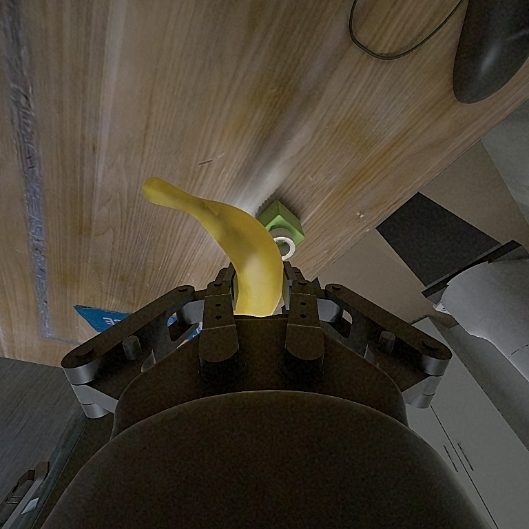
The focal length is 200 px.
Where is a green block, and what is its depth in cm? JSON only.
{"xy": [273, 219], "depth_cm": 26.5}
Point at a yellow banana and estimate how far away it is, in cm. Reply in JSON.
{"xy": [262, 270], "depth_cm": 12.4}
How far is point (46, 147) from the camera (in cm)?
24.9
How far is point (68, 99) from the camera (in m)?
0.220
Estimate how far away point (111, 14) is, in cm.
18.1
